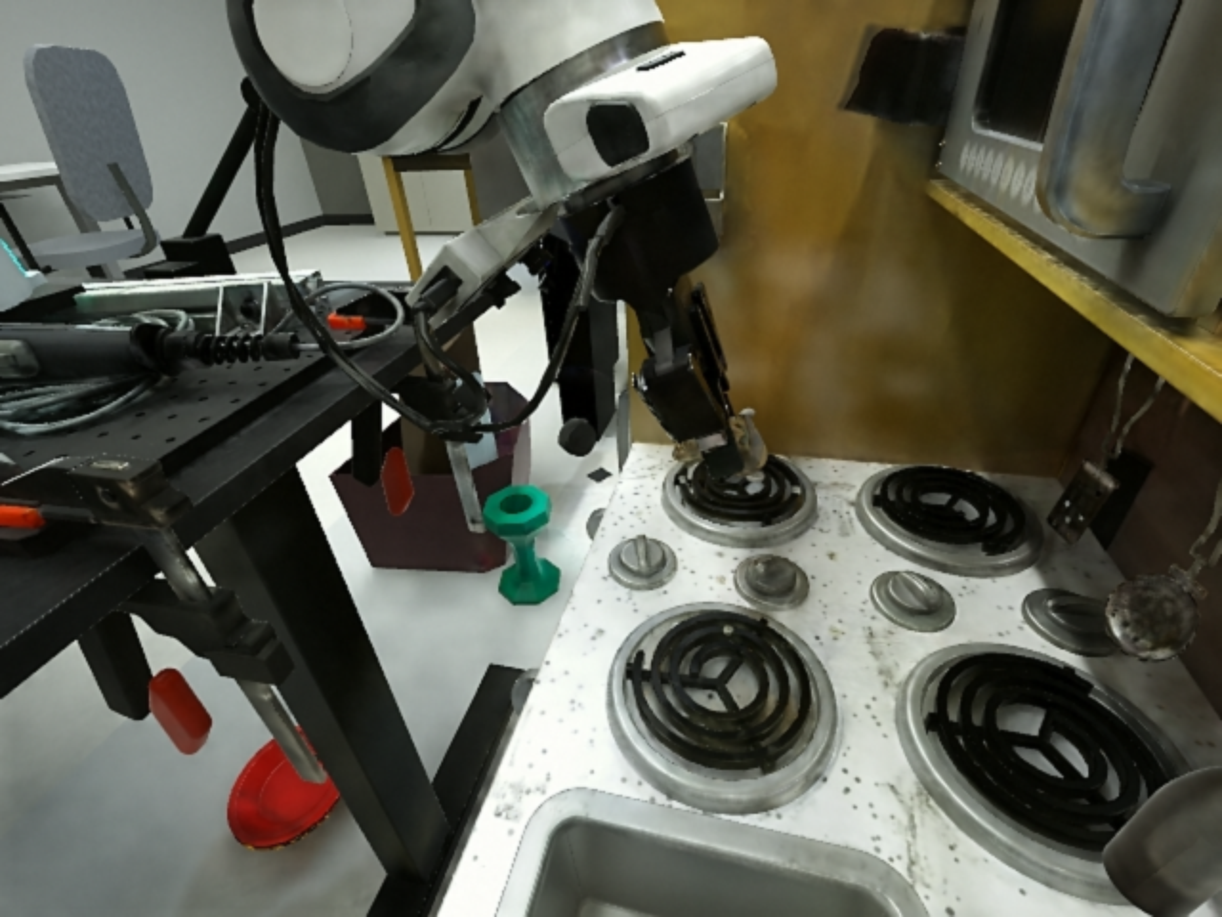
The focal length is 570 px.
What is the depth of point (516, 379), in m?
2.119
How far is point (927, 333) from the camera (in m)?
0.470
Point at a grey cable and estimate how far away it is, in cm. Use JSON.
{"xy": [67, 398], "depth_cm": 35.2}
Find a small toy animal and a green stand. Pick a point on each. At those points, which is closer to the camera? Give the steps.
Small toy animal: pixel (745, 442), depth ≈ 35.4 cm
Green stand: pixel (522, 583), depth ≈ 118.9 cm
Comparison: 35.4 < 118.9
Closer: small toy animal
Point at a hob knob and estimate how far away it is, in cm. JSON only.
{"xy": [1058, 606], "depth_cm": 36.6}
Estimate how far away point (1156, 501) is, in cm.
38.2
